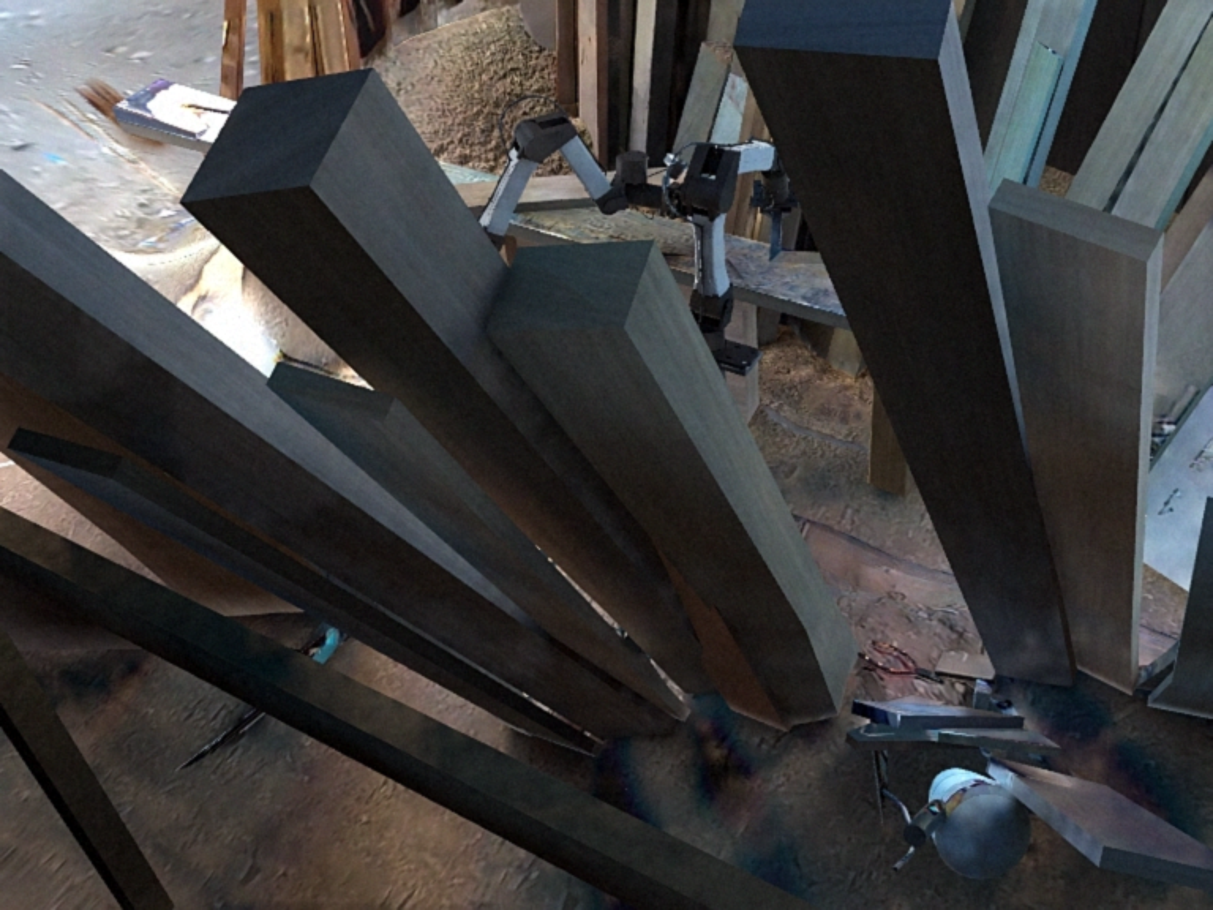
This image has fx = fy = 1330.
Taking depth into account, the pale blue cylinder at (978, 811) and the leaning plank at (589, 327) are 1.32 m apart.
The physical width of the pale blue cylinder at (978, 811) comes out to 0.18 m.
The estimated depth of the pale blue cylinder at (978, 811) from the camera is 2.24 m.
The vector from the short flat wood block at (950, 659) to the blue grey leaning slab at (1066, 22) has a length of 1.40 m.
The camera sees the short grey board at (931, 718) at a depth of 2.50 m.
